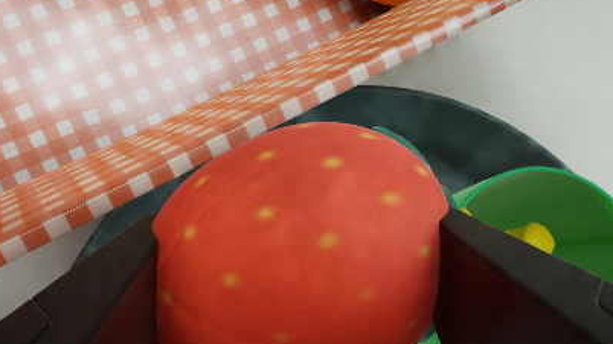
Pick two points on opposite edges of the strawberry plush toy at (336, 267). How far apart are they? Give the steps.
Real size ≈ 4.2 cm
Opposite edges: (157, 275), (438, 264)
Size in pixels = √((438 - 157)² + (275 - 264)²) = 281 px
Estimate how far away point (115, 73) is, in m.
0.246
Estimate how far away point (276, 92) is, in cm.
18.1
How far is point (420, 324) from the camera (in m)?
0.102
